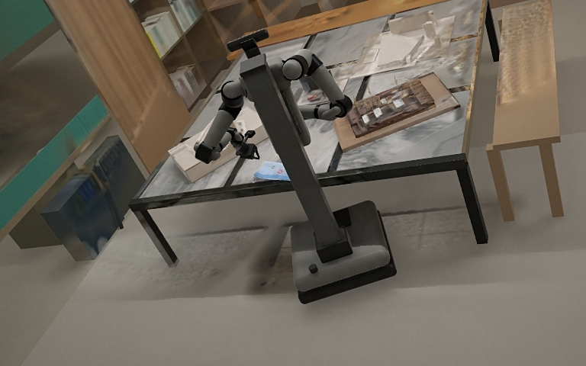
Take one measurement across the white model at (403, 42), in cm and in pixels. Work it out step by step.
True size: about 58.2 cm
Edges: (360, 53), (452, 30)
Size in the image = sqrt((452 - 360)^2 + (53 - 30)^2) = 95 px
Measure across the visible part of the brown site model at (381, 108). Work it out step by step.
True size: about 61.8 cm
Edges: (334, 128), (444, 84)
Size in the image = sqrt((444 - 334)^2 + (128 - 84)^2) = 118 px
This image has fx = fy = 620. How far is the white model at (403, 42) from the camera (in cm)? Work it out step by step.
Distance = focal length * true size / size in the image = 620 * 58.2 / 95 = 379.8 cm
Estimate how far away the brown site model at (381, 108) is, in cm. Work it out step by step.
Distance = focal length * true size / size in the image = 620 * 61.8 / 118 = 324.7 cm
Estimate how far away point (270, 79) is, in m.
2.47
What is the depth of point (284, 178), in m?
3.08
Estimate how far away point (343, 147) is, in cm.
312.3
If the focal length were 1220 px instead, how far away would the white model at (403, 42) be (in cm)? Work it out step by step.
Distance = focal length * true size / size in the image = 1220 * 58.2 / 95 = 747.4 cm
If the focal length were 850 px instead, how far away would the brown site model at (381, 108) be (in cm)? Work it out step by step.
Distance = focal length * true size / size in the image = 850 * 61.8 / 118 = 445.2 cm
